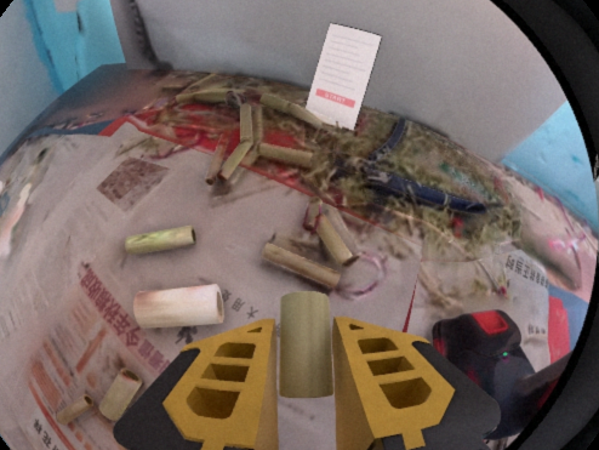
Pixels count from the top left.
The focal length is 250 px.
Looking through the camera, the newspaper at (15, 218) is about twenty centimetres away.
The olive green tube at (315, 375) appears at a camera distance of seven centimetres.
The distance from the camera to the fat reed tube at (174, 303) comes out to sixteen centimetres.
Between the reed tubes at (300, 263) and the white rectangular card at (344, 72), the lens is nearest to the reed tubes.
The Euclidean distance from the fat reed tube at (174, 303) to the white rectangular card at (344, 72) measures thirty-three centimetres.
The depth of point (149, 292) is sixteen centimetres.
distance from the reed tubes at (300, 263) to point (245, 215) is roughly eight centimetres
